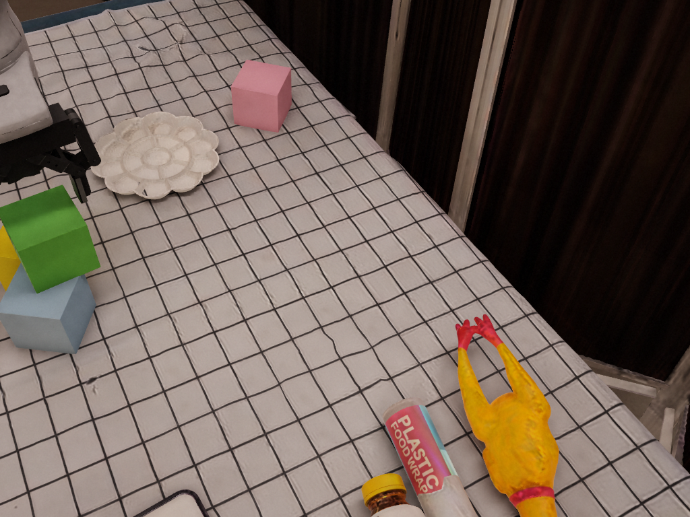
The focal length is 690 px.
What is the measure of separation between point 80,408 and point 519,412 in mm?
458

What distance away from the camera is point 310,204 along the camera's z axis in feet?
3.102

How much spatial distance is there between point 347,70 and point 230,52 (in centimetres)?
46.7

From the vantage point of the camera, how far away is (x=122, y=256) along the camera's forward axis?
872 millimetres

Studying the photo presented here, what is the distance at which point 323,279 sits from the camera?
86.6 centimetres

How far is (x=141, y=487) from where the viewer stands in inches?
26.99

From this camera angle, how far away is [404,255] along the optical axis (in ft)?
2.941

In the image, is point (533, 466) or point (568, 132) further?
point (568, 132)

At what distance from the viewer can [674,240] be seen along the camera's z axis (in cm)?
109.9

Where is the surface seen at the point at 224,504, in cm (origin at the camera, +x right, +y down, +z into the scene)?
(-11.8, 24.2, 68.3)

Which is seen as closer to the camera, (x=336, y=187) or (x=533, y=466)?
(x=533, y=466)

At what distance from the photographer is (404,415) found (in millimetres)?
705

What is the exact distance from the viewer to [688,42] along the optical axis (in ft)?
2.786

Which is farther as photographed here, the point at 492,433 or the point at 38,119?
the point at 492,433

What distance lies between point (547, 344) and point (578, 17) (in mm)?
411

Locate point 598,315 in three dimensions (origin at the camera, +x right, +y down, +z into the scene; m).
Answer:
(0.474, 0.106, 1.296)

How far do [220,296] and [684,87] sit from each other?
65.0 cm
